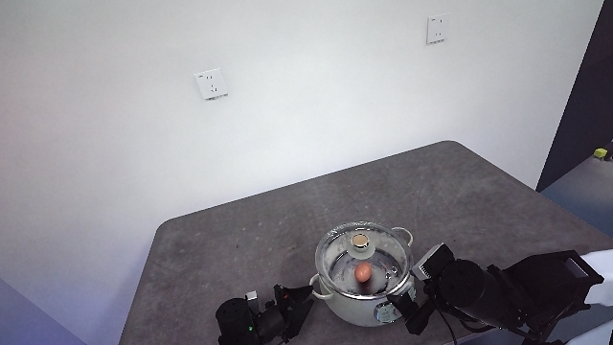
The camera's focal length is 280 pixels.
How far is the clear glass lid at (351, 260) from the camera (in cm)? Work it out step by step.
Actual size ≈ 23.2 cm
Opposite edges: (315, 260), (411, 260)
Apparent size = 411 - 315 = 96 px
Distance from the camera = focal length · actual size / apparent size = 280 · 23.2 / 96 = 67.7 cm
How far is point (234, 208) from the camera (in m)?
1.175
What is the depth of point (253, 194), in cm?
123.1
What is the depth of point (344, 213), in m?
1.035
